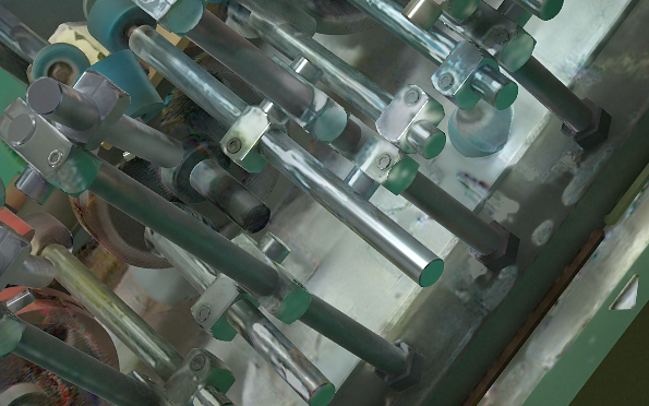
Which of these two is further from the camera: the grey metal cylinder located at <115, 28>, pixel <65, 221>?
Pixel <65, 221>.
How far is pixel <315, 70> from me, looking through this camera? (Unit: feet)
5.5ft.
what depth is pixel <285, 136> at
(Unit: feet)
5.4ft.
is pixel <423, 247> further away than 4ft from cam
Yep.
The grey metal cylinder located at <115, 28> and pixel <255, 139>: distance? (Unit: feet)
0.6ft.
